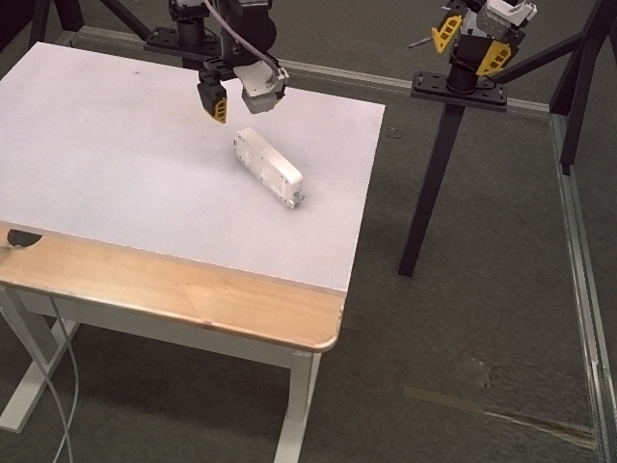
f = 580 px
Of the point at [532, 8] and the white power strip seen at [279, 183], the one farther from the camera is the white power strip seen at [279, 183].
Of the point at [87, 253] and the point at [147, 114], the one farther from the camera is the point at [147, 114].
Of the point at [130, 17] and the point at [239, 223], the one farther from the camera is the point at [130, 17].
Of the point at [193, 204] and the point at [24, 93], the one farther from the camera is the point at [24, 93].
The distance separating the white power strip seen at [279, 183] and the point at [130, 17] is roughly 1.732 metres.
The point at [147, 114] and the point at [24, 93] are 0.265 metres apart.
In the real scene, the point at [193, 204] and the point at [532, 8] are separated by 0.617 metres, point to point.
